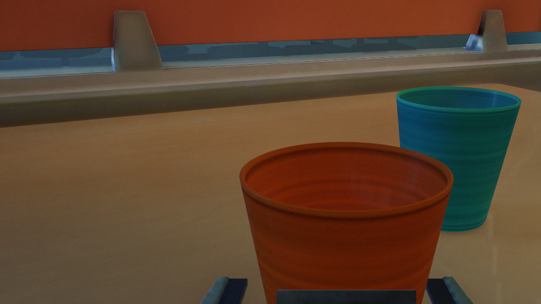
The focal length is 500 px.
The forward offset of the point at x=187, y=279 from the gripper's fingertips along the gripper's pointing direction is 4.8cm.
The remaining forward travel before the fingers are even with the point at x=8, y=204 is 15.2cm.
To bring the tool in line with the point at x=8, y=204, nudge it left.
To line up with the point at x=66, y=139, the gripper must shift left.
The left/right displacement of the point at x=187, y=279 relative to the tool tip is 8.0cm left.
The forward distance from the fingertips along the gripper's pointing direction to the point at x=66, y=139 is 33.2cm.
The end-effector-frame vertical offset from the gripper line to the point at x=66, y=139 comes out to 1.1cm up.
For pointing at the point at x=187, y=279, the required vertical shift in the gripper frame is down.
